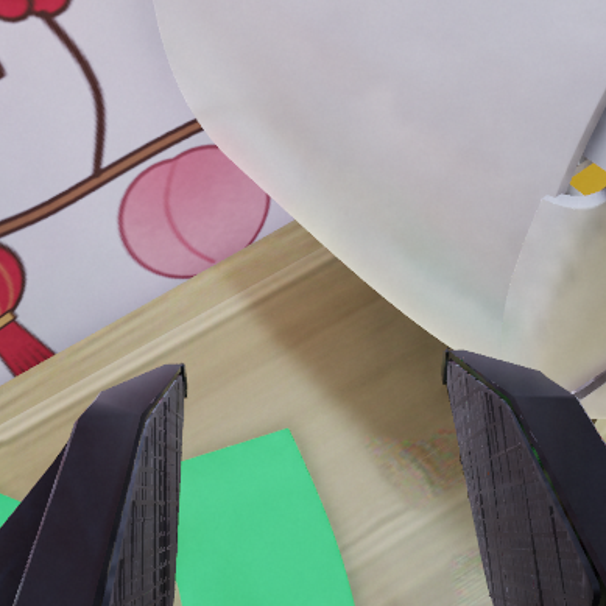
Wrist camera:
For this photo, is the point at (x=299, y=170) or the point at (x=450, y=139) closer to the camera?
the point at (x=450, y=139)
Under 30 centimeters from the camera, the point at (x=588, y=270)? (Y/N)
Y
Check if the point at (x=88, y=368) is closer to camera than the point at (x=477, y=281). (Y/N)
N
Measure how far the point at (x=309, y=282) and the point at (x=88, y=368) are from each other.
10.6 centimeters
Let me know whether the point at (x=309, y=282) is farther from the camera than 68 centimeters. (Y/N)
N
